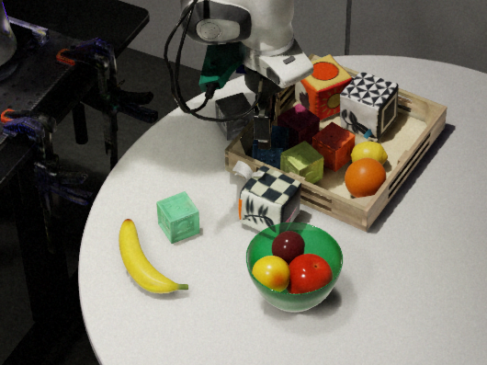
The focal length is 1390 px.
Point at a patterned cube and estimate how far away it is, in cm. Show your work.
Location: (379, 105)
Endpoints: (359, 134), (378, 77)
Apparent size = sqrt((378 - 359)^2 + (134 - 77)^2) = 60 px
Physical size ≈ 10.7 cm
Distance = focal length * physical size / apparent size = 1390 * 10.7 / 60 = 247.9 cm
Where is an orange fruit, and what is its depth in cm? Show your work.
Location: (368, 176)
Endpoints: (346, 187), (383, 168)
Apparent size = sqrt((383 - 346)^2 + (187 - 168)^2) = 42 px
Physical size ≈ 7.1 cm
Distance = focal length * physical size / apparent size = 1390 * 7.1 / 42 = 235.0 cm
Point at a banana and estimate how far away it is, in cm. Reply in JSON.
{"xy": [128, 236], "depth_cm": 227.2}
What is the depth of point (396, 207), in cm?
237.2
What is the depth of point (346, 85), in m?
2.48
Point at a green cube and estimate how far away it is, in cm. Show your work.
Location: (185, 223)
Endpoints: (170, 196), (186, 237)
Apparent size = sqrt((186 - 170)^2 + (237 - 196)^2) = 44 px
Physical size ≈ 7.4 cm
Distance = focal length * physical size / apparent size = 1390 * 7.4 / 44 = 233.8 cm
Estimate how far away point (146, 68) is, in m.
3.74
